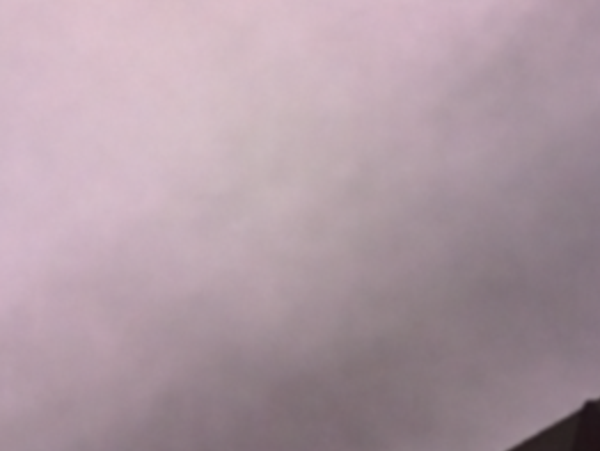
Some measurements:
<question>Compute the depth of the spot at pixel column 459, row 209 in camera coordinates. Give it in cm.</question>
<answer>Roughly 34.4 centimeters from the viewpoint.</answer>
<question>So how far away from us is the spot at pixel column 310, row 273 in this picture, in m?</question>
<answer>Looks like 0.336 meters.</answer>
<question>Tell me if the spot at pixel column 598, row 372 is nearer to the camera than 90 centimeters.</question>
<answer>yes</answer>
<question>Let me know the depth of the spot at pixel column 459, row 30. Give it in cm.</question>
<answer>Depth: 32.0 centimeters.</answer>
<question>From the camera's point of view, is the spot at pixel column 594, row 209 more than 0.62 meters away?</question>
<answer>no</answer>
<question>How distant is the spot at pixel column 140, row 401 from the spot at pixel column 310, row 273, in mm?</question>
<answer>roughly 66 millimeters</answer>
